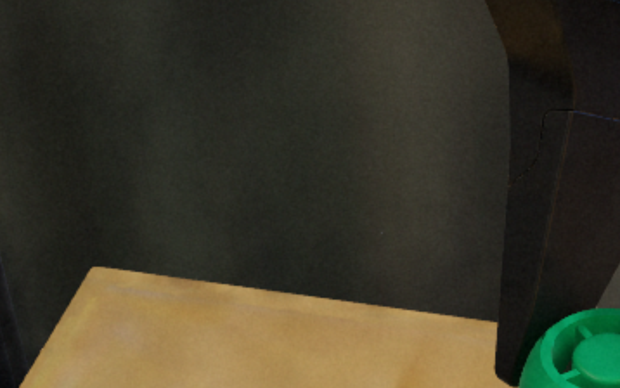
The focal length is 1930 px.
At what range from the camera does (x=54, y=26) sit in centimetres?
107.9

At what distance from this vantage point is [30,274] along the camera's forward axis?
1193mm

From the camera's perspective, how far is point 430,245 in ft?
3.697

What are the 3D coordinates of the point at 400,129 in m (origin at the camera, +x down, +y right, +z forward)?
(-0.036, 0.051, 1.077)

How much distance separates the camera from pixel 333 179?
110.7 cm

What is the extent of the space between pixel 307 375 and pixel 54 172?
383 millimetres

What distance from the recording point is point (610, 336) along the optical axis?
0.331 m

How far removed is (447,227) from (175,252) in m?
0.171

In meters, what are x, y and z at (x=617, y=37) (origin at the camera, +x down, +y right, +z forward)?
(-0.026, 0.052, 0.326)

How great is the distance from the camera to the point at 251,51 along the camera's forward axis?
106.5 cm

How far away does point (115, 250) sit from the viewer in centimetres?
117.7

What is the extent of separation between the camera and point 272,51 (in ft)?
3.481

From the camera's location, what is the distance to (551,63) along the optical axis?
1.060ft

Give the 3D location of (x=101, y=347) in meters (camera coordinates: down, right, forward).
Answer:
(0.066, -0.090, 0.826)
